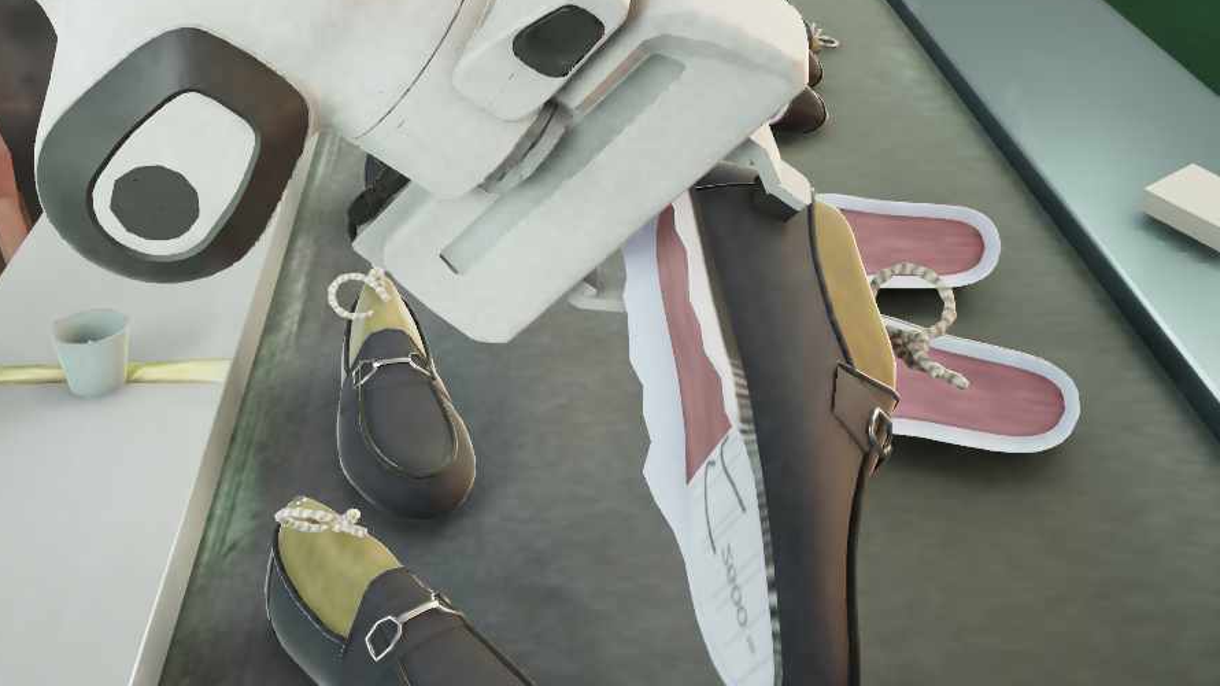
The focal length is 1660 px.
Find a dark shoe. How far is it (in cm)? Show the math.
Location: (416, 469)
Edges: (337, 418), (436, 375)
Span in pixels = √((436 − 337)² + (418 − 375)²) = 108 px
Actual span ≈ 7.3 cm
Distance from the camera = focal length × actual span / span in pixels = 1660 × 7.3 / 108 = 112.2 cm
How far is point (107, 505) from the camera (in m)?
1.015
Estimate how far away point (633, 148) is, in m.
0.640
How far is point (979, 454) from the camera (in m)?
1.093
